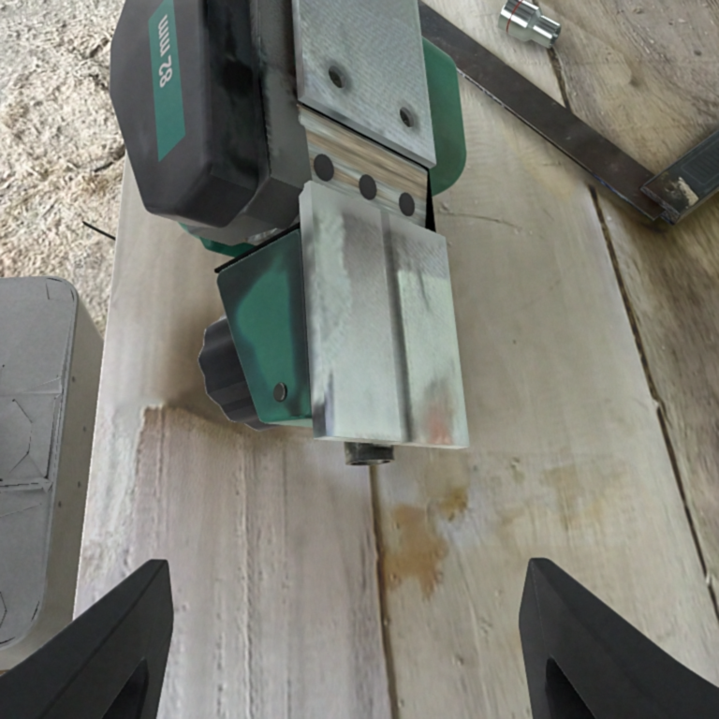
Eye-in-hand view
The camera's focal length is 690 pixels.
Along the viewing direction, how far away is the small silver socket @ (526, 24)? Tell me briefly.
Depth: 45 centimetres.
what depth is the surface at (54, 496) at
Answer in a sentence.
Its depth is about 84 centimetres.
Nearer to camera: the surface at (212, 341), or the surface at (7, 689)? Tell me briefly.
The surface at (7, 689), by the look of it.
